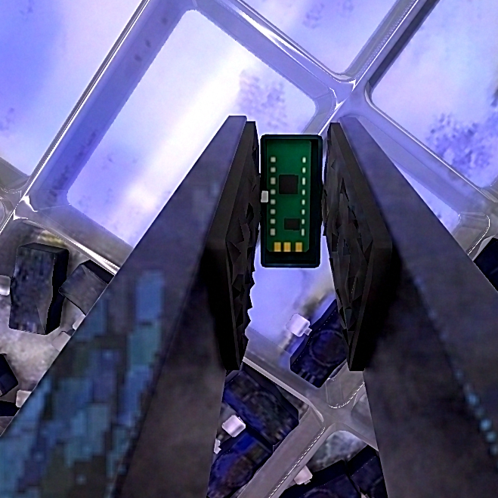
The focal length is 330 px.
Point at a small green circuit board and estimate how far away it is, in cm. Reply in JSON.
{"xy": [289, 227], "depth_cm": 8.3}
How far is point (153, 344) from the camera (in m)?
0.024
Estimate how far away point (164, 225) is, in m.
0.036
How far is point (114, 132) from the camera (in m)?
0.123
